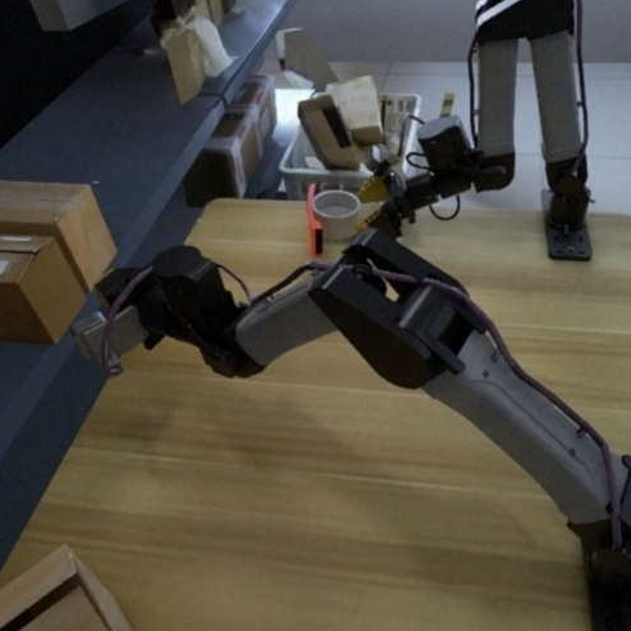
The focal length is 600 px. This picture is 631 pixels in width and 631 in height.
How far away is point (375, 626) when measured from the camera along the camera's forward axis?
23.49 inches

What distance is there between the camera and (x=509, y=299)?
909 millimetres

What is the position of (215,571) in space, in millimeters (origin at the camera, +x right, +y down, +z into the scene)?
(-109, 280, 658)

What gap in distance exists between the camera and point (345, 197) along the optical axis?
108.1 centimetres

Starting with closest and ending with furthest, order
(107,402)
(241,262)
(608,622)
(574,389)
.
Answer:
(608,622) < (574,389) < (107,402) < (241,262)

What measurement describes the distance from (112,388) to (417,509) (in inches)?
18.16

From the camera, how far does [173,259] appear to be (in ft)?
2.237

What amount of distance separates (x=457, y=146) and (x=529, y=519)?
0.575 m

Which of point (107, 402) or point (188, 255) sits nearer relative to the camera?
point (188, 255)

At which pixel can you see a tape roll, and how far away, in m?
[316,226], 0.993 m

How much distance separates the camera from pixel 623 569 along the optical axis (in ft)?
1.660

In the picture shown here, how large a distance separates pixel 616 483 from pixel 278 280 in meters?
0.632

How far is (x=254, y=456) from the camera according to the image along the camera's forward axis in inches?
29.83

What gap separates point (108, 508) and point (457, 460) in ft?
1.394

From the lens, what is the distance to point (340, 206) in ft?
3.599

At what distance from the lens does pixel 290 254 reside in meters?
1.044

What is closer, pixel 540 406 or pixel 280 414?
pixel 540 406

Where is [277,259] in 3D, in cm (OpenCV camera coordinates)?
(-6.4, -9.7, 103.7)
